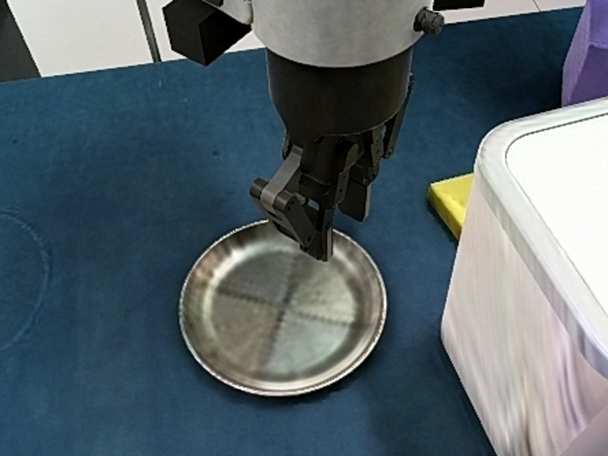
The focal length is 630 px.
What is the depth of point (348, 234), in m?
0.47
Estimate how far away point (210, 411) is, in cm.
39.9
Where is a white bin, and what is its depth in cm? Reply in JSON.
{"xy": [603, 303], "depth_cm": 23.5}
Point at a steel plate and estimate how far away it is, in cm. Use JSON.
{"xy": [244, 299], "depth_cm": 44.3}
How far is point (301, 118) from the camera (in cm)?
32.2
